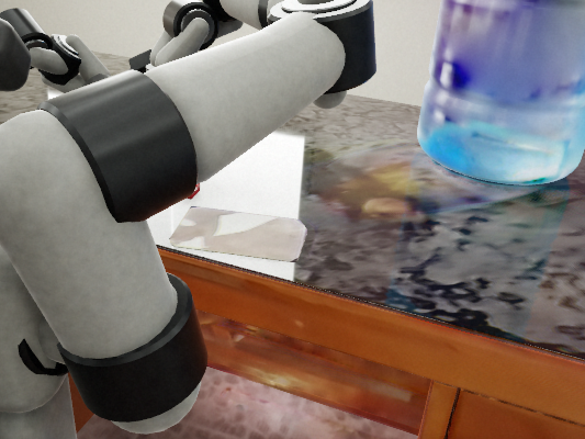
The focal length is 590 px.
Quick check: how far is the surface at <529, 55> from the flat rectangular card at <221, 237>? approx 47.3 cm
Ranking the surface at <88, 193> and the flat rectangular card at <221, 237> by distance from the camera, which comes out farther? It would be the flat rectangular card at <221, 237>.
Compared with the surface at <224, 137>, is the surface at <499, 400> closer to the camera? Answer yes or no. no
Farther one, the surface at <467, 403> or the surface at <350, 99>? The surface at <350, 99> is deeper.
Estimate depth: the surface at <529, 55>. Somewhere near 77.8 cm.
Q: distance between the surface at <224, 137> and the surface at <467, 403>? Looks like 40.0 cm.
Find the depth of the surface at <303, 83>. Looks like 42.0 cm.
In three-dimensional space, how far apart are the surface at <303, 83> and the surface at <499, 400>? I get 38.1 cm.
